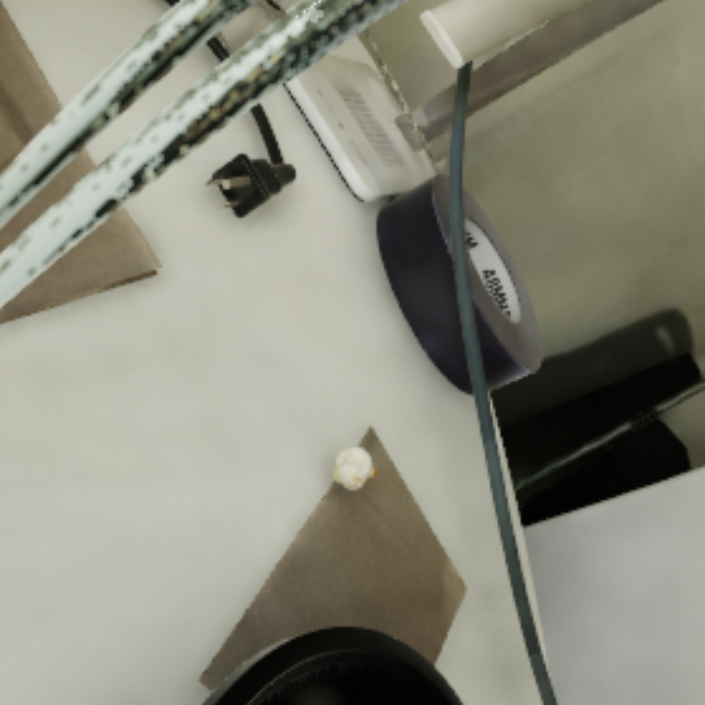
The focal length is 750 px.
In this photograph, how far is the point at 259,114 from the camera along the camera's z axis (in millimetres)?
417

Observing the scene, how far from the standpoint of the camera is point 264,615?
0.258 metres

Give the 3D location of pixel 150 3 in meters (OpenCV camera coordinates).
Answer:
(-0.106, -0.205, 0.395)

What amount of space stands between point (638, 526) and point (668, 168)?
0.526 metres

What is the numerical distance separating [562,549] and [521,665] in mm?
673

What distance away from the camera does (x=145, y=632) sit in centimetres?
21.3

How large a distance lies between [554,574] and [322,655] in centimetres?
95.7

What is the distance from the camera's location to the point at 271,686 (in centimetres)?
17.3

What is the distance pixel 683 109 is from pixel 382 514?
2.819ft

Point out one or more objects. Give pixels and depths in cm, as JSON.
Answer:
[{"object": "dark cord", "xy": [499, 506], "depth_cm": 41.8}]

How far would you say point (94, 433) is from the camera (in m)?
0.231

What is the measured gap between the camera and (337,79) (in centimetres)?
55.1

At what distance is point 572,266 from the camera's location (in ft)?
4.242

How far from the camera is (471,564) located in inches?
16.70

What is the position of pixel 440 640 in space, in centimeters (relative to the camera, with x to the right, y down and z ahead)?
(4.8, 14.0, 35.5)
